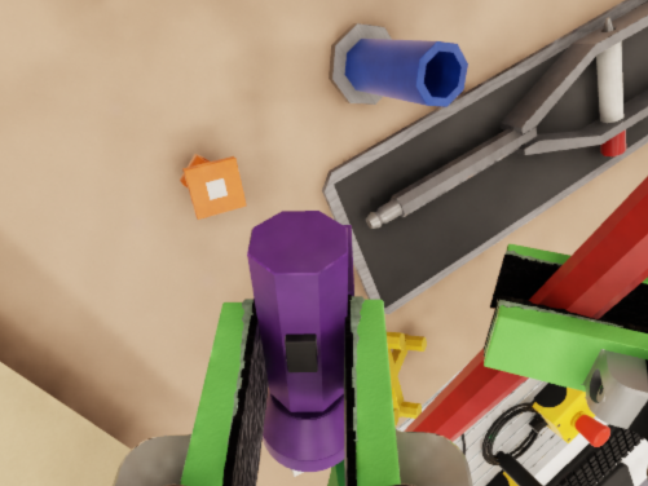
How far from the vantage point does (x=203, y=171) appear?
27.3cm

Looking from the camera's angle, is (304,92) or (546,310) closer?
(546,310)

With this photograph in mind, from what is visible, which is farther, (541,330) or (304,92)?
(304,92)

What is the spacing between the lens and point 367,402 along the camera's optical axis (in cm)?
8.5

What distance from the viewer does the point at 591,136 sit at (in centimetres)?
39.7

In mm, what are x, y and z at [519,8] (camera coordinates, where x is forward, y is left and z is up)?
(360, -138, 165)

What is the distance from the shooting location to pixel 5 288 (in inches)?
11.19

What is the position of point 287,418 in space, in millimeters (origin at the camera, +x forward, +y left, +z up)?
(114, 8, -40)

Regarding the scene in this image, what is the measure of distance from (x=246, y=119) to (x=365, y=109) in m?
0.081

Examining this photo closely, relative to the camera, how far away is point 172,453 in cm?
8.3

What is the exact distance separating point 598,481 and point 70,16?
1.220 meters

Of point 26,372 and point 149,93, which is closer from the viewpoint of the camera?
point 149,93

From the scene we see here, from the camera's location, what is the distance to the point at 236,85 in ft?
0.978

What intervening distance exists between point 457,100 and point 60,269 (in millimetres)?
278

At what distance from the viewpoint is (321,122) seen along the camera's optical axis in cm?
32.8

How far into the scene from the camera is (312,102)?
12.63 inches

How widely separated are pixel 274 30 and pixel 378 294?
200 millimetres
